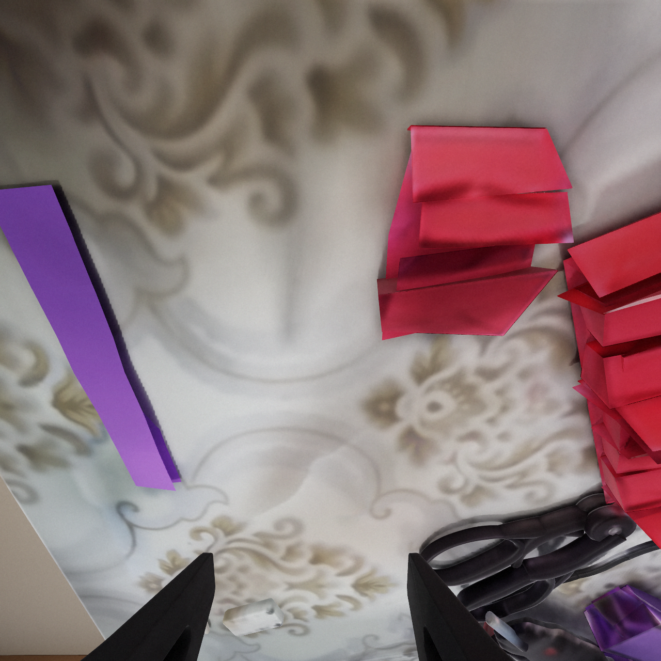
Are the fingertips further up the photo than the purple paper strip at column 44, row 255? No.
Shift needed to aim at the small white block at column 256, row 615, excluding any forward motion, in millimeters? 47 mm to the left, 150 mm down.
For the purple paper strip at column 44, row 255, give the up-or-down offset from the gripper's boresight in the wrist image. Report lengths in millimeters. 95 mm up.
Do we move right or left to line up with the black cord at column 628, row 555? Right.
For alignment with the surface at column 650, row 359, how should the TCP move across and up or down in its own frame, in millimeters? 122 mm to the right, 58 mm up.
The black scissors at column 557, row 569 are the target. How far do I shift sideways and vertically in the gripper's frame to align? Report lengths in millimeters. 141 mm to the right, 83 mm down.
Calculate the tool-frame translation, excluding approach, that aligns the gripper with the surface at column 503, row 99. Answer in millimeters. 62 mm to the right, 144 mm up.
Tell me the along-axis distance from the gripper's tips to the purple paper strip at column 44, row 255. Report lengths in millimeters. Approx. 40 mm.
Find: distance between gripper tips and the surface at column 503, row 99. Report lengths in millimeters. Approx. 160 mm.
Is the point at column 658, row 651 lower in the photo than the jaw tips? Yes.
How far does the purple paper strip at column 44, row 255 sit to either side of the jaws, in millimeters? 104 mm to the left.
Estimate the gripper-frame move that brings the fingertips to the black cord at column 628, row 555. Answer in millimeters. 190 mm to the right, 81 mm down, 80 mm forward.
